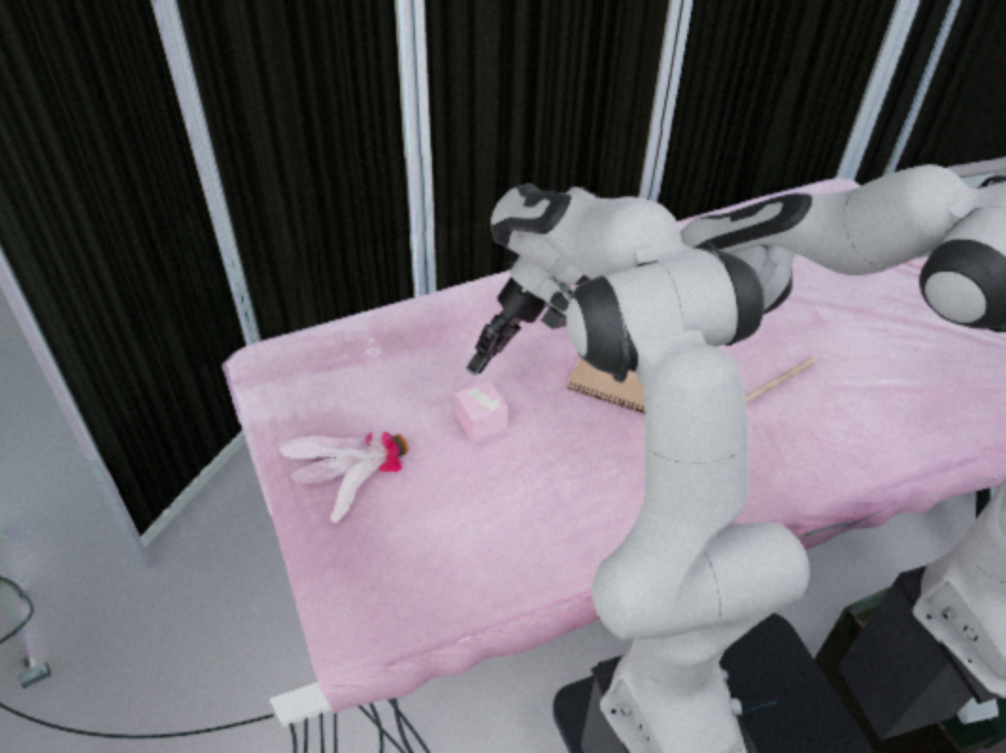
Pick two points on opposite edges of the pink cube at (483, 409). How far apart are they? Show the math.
Real size ≈ 8.9 cm
Endpoints: (458, 420), (503, 401)
Apparent size = √((503 - 458)² + (420 - 401)²) = 49 px
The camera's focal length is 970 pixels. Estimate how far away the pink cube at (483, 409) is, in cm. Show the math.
Distance from the camera = focal length × real size / apparent size = 970 × 8.9 / 49 = 176.2 cm
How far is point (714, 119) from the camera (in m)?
2.16
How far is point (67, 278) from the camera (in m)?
1.82
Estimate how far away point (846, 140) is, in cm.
247.3
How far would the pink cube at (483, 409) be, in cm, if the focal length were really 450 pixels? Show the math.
Distance from the camera = focal length × real size / apparent size = 450 × 8.9 / 49 = 81.7 cm
